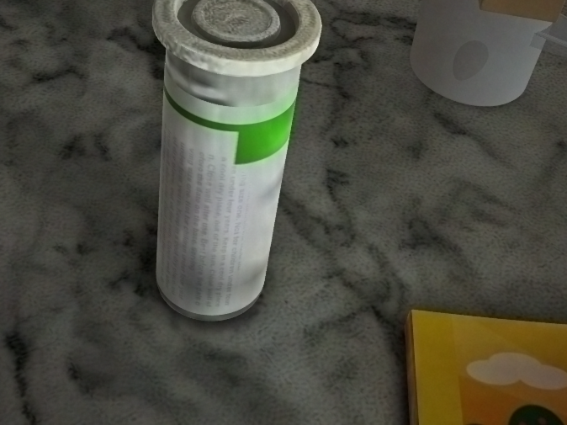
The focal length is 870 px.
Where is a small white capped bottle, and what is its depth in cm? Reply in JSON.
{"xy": [213, 258], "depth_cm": 20.7}
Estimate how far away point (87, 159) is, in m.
0.262
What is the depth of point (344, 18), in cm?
33.9
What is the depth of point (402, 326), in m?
0.235
